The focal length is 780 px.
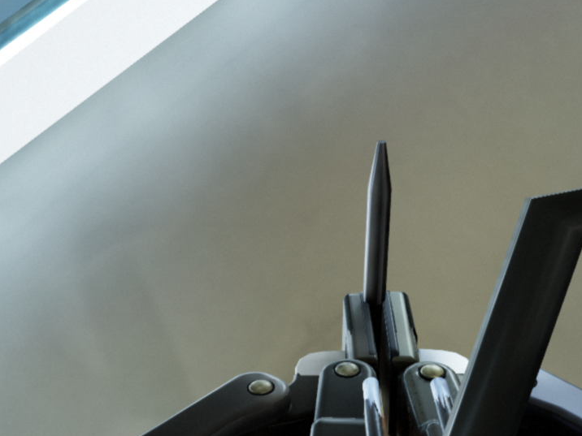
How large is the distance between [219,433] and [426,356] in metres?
0.057

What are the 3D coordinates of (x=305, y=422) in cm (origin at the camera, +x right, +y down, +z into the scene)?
(0.3, 4.2, 16.0)

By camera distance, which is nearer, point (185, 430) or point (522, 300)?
point (522, 300)

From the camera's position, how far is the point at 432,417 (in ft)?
0.492

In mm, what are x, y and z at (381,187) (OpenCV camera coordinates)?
(21, -7, 184)

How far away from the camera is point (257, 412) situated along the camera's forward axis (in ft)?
0.503

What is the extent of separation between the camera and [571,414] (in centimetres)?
14.8

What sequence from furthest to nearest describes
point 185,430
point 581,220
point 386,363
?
point 386,363
point 185,430
point 581,220

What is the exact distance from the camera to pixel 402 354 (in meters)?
0.175

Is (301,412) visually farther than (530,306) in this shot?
Yes

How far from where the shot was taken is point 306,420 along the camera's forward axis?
0.160 metres

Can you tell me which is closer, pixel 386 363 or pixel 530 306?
pixel 530 306

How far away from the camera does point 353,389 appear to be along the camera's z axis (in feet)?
0.521

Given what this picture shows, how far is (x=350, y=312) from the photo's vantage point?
0.642 ft

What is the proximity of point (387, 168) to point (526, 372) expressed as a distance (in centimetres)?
13.6

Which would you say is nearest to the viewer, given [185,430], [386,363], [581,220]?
[581,220]

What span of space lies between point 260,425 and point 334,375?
19mm

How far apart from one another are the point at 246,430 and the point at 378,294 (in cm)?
5.9

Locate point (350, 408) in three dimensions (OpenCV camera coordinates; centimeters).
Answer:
(1.2, 3.7, 15.3)

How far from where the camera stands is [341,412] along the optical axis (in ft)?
0.497

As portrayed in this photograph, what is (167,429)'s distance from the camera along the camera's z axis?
0.147 metres

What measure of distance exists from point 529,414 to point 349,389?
36 millimetres

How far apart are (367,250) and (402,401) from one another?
0.136ft
